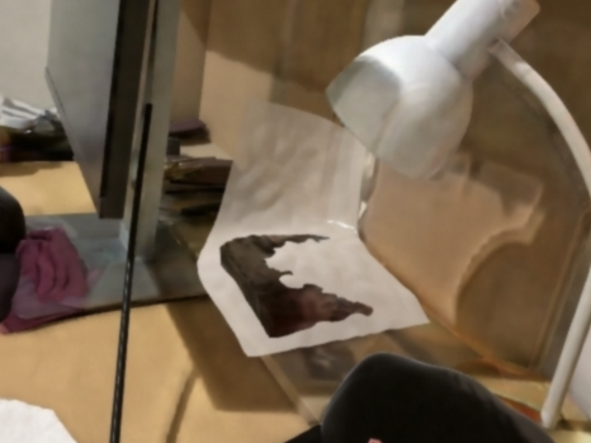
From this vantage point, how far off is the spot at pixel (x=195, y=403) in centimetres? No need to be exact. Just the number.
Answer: 48
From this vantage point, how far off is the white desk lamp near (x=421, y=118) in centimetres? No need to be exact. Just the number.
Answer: 40
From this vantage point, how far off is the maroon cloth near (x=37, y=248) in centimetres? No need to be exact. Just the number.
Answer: 62
